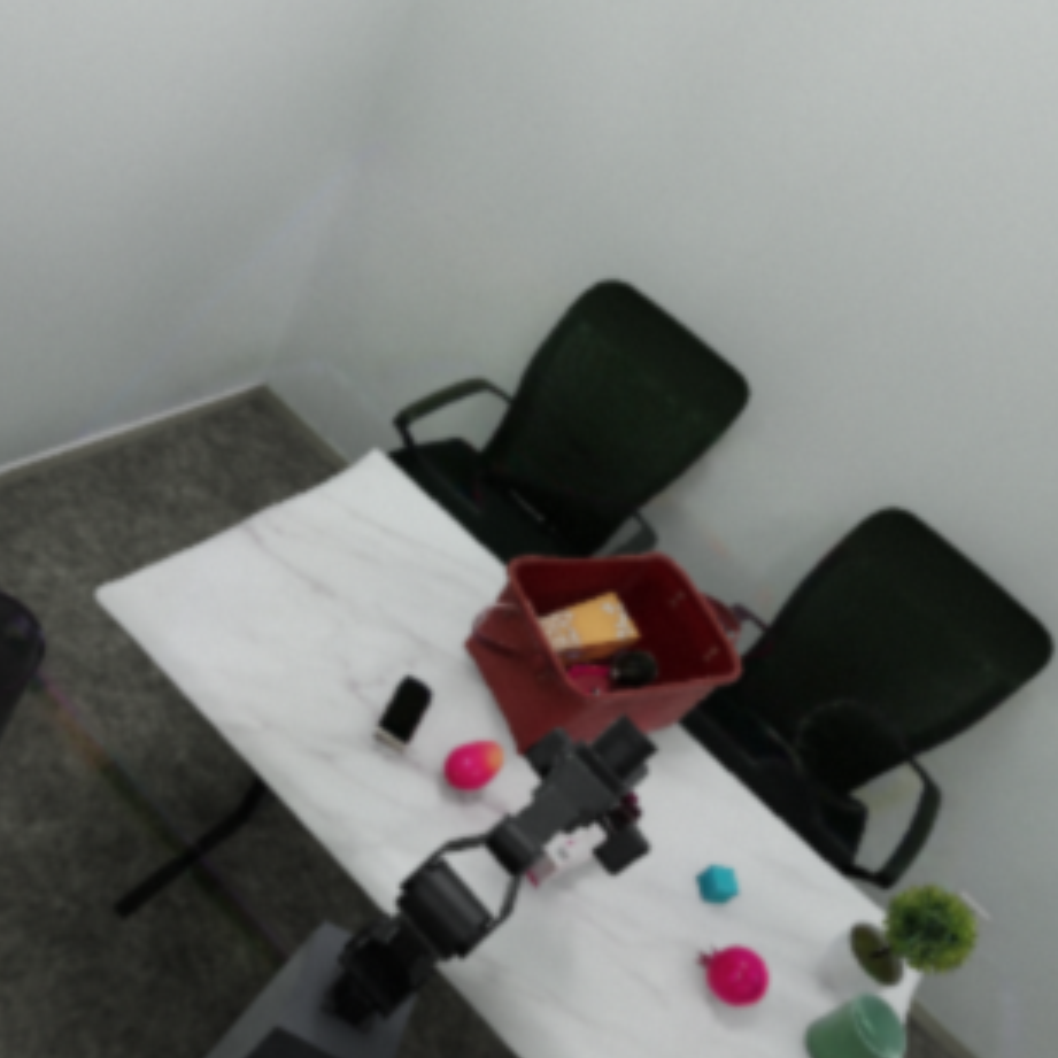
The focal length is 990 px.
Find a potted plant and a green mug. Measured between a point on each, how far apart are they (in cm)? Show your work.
Potted plant: at (935, 928), depth ~ 133.9 cm
Green mug: at (852, 1042), depth ~ 131.8 cm
Offset across the image ~ 18.9 cm
Depth offset = 133.9 - 131.8 = 2.1 cm
Straight-line distance = sqrt(offset across the image**2 + depth offset**2) = sqrt(18.9**2 + 2.1**2) = 19.0 cm
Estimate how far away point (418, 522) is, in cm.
173.2
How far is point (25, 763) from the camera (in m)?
1.92
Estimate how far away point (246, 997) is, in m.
1.82
